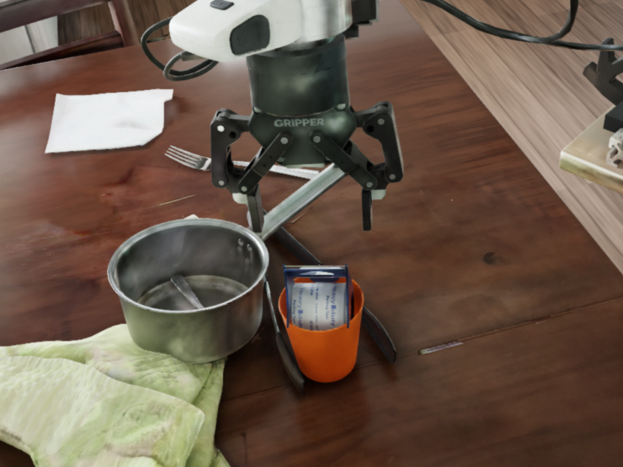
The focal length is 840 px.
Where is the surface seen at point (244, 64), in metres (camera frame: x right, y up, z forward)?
(-0.101, 0.256, 1.281)

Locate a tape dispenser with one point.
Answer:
(328,304)

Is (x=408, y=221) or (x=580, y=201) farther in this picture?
(x=580, y=201)

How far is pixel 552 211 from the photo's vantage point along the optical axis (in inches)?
38.01

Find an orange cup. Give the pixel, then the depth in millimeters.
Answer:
(326, 349), 757 millimeters

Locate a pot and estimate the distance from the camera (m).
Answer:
(149, 306), 0.880 m

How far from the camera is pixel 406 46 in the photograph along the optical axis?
128.4 centimetres

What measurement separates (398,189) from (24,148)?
0.518 meters

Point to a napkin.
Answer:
(142, 117)

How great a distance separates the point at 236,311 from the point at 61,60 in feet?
2.387

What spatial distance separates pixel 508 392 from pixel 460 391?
0.144 ft

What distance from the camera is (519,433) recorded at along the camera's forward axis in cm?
74.1

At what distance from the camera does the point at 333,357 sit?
76.9 cm

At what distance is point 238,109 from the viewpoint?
3.892 feet

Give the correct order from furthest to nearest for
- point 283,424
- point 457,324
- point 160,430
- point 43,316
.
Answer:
point 43,316 → point 457,324 → point 283,424 → point 160,430

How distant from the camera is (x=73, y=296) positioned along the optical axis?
0.921m

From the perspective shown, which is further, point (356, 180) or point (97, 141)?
point (97, 141)

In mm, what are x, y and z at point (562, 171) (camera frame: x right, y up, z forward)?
(670, 165, 2247)

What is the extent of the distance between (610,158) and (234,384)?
1.703 feet

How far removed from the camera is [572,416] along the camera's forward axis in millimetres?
750

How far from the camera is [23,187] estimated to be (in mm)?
1084

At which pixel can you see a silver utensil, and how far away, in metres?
(204, 162), 1.090 metres
